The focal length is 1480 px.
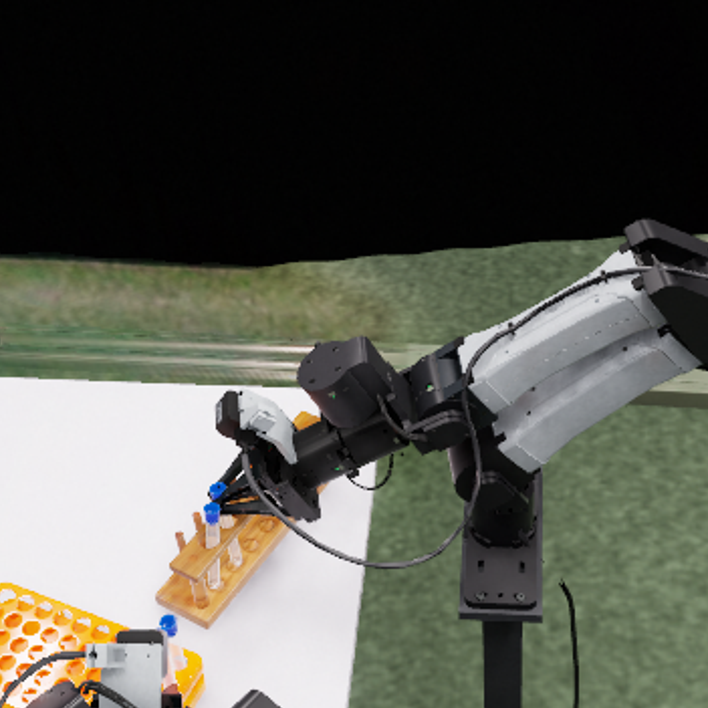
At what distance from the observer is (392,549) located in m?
2.254

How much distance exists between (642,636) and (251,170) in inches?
41.77

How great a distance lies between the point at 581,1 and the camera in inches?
94.42

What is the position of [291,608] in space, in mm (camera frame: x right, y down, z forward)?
(-63, 254, 1473)

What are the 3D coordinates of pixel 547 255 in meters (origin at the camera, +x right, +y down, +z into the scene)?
(0.351, -0.179, 2.721)

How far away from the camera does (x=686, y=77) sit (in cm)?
249.3

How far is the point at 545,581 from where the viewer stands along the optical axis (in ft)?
7.175

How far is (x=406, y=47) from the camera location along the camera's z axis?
2.452 m

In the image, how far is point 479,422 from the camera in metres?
1.358

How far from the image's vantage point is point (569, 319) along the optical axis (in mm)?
1304

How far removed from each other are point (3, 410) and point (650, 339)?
776 mm

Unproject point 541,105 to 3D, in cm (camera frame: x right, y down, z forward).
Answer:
(31.8, -42.2, 255.0)

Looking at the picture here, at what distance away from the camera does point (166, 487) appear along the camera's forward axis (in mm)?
1602

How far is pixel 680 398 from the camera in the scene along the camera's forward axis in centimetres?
240.4

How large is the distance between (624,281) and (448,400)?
18.6 centimetres
